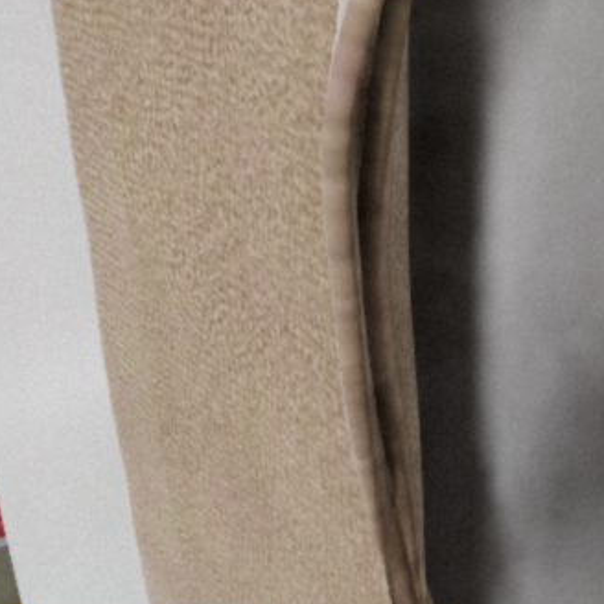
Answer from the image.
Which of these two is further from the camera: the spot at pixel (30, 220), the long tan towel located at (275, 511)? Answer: My answer is the spot at pixel (30, 220).
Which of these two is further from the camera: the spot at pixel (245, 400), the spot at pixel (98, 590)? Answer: My answer is the spot at pixel (98, 590).
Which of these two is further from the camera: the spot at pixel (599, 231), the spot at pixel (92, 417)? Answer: My answer is the spot at pixel (92, 417).
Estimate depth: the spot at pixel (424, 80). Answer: The depth is 14.8 centimeters.
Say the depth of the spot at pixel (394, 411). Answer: 13.1 centimeters.
